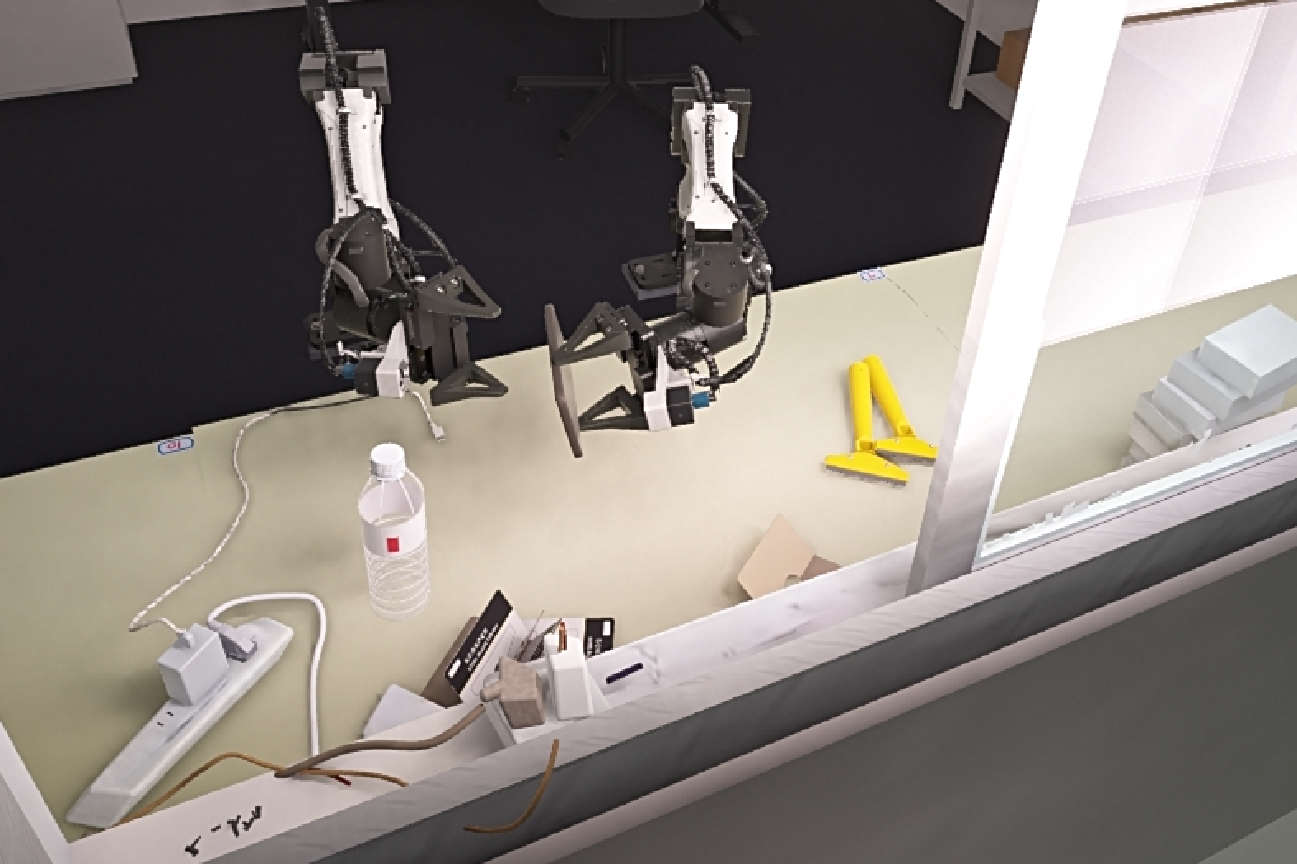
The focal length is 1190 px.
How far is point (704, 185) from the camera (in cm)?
134.2
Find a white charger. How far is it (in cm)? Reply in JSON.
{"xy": [188, 683], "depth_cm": 112.9}
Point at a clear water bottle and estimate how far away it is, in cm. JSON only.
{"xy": [389, 544], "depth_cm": 119.9}
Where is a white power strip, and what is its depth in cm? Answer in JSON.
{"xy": [154, 757], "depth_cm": 110.3}
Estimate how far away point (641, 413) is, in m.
1.252
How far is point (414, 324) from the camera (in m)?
1.229
